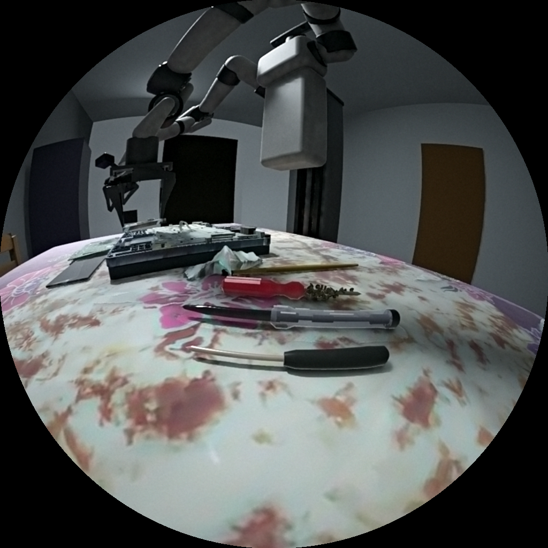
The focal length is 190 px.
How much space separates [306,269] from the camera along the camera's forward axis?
20.0cm

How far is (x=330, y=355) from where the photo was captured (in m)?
0.070

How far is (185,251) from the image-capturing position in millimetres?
189

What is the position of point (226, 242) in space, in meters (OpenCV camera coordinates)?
(-0.057, -0.038, 0.218)

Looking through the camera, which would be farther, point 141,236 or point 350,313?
point 141,236

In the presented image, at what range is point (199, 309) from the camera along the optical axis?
0.333 ft

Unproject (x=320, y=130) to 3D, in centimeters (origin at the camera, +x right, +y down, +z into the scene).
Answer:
(10.9, -33.5, 34.3)

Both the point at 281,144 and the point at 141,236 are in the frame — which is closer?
the point at 141,236

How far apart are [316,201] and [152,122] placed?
421 millimetres

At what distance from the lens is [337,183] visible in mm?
493

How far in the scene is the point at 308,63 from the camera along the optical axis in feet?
0.813

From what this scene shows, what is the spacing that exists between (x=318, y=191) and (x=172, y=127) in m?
0.550

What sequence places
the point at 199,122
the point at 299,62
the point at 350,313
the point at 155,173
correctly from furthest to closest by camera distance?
the point at 199,122 > the point at 299,62 > the point at 155,173 > the point at 350,313

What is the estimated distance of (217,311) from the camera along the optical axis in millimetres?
101

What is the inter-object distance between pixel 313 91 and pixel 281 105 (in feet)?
0.296

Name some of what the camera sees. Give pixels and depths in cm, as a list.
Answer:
- crumpled white tissue (228, 261): 17.6 cm
- clear handled thin screwdriver (342, 319): 9.7 cm
- black handled small screwdriver (310, 361): 6.9 cm
- red handled screwdriver (271, 289): 13.4 cm
- open laptop chassis (201, 242): 20.6 cm

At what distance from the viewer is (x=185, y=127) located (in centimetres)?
49.5

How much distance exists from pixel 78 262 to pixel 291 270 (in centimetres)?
32.1
